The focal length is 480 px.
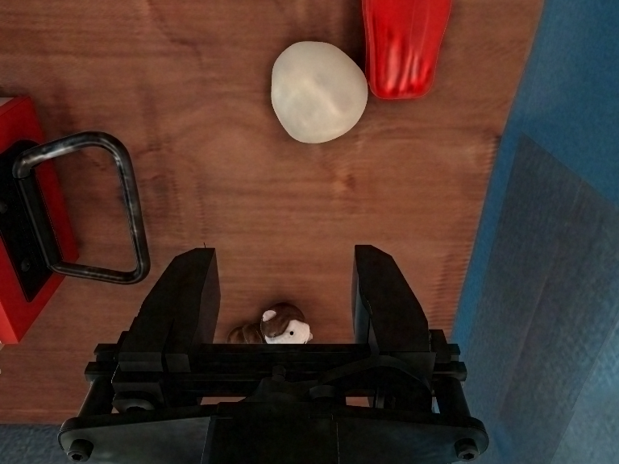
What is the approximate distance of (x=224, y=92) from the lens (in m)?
0.280

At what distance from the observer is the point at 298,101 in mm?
245

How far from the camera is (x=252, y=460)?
0.322ft

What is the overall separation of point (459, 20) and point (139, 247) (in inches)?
8.80

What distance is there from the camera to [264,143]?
29.7 cm

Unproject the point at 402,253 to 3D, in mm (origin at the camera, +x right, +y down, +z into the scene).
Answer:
(66, 15, 340)

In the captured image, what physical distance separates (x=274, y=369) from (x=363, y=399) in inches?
13.23

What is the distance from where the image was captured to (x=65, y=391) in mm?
429

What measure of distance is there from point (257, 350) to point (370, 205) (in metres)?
0.203

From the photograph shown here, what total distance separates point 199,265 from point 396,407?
71 millimetres

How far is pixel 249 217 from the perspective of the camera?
0.326 metres

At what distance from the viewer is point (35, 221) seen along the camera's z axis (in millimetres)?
274

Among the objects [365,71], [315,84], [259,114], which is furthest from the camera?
[259,114]

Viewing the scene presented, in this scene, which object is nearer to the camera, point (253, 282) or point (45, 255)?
point (45, 255)

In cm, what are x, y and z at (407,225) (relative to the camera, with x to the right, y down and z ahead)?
(6.7, -0.4, 32.8)

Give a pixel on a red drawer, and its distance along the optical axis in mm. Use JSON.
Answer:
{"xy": [26, 232], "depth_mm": 273}

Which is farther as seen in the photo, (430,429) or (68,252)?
(68,252)

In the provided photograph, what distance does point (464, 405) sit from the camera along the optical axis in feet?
0.389
